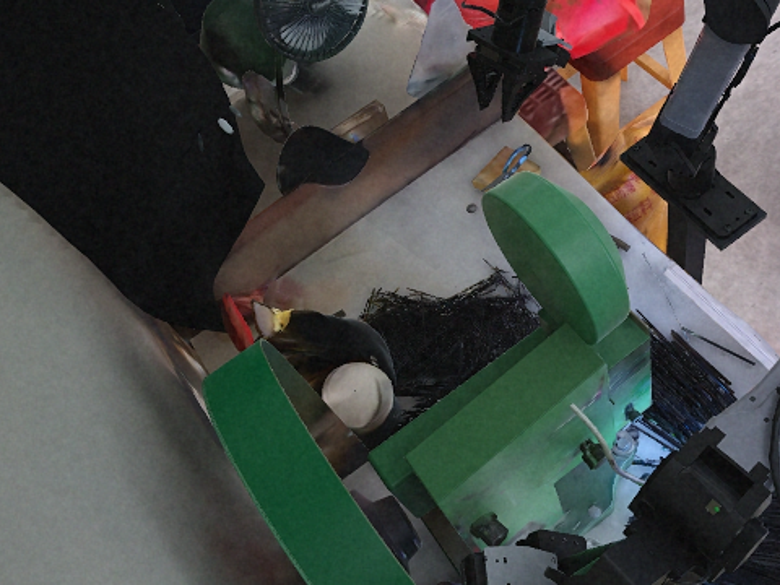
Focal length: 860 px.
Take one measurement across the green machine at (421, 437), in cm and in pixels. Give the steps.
Real size ≈ 32.6 cm
Edge pixels: (273, 534), (630, 301)
Size in the image = √((630 - 273)² + (534 - 301)²) = 426 px
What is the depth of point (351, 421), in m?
1.030
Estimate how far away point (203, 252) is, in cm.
112.7
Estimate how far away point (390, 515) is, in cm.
81.7
